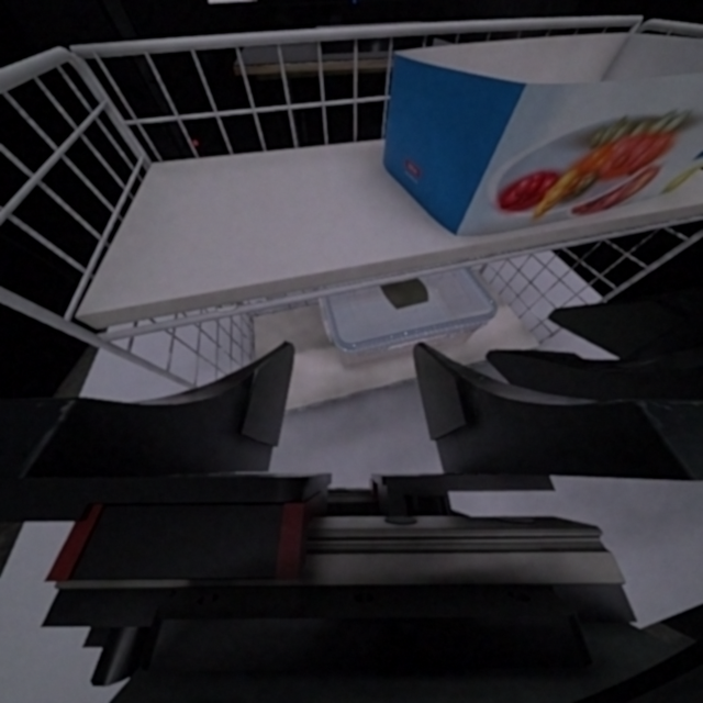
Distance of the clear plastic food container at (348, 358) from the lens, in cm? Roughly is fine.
24 cm
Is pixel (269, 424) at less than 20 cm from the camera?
yes
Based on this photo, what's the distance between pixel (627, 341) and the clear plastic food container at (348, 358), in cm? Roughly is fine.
24 cm
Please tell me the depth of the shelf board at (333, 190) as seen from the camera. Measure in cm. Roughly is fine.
13 cm
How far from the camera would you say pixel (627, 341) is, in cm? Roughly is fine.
17 cm
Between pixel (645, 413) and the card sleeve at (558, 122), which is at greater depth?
the card sleeve at (558, 122)
